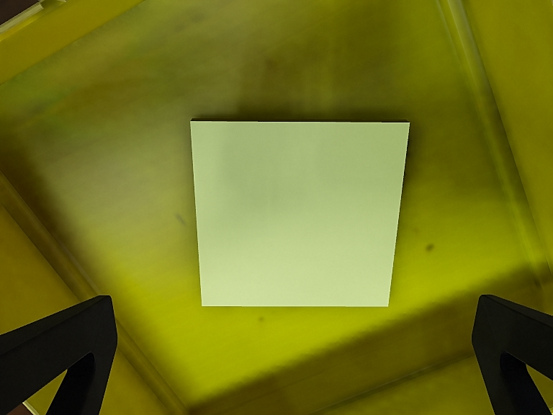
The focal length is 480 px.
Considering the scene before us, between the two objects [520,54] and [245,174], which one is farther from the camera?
[245,174]

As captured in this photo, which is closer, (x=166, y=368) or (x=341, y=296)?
(x=341, y=296)

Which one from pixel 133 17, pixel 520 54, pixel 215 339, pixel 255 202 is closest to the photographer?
pixel 520 54

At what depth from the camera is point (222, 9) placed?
0.160 m

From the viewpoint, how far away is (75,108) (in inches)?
6.77

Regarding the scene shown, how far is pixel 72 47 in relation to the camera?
6.45 inches

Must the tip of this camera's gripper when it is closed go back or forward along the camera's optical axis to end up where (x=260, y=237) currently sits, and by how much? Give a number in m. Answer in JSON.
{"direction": "forward", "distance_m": 0.066}

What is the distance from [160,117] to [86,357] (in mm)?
94

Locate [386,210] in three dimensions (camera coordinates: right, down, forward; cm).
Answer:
(4.1, 0.1, 18.2)

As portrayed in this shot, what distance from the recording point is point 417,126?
0.176 meters

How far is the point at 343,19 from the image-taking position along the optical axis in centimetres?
16.1

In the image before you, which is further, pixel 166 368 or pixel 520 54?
pixel 166 368

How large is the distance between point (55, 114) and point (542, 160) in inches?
6.54

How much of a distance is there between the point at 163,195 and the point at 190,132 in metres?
0.027

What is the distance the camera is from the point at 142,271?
0.199 metres

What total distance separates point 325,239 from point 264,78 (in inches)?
2.55

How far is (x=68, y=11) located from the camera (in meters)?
0.109

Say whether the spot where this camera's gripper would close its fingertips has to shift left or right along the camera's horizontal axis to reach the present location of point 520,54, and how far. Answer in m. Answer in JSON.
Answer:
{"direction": "right", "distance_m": 0.064}

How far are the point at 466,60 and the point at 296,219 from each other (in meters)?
0.081

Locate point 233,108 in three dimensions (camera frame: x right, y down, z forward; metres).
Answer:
(-0.015, -0.035, 0.172)

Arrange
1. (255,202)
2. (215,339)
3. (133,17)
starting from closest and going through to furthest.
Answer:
(133,17) < (255,202) < (215,339)

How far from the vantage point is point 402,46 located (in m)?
0.165

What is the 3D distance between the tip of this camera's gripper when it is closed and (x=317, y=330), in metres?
0.096

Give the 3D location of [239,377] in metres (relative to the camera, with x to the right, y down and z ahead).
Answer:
(-0.017, 0.078, 0.221)

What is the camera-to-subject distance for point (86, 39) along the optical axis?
0.163 meters

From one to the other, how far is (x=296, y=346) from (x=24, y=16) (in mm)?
165

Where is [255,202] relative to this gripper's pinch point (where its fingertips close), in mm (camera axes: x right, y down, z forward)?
(-12, -29, 61)
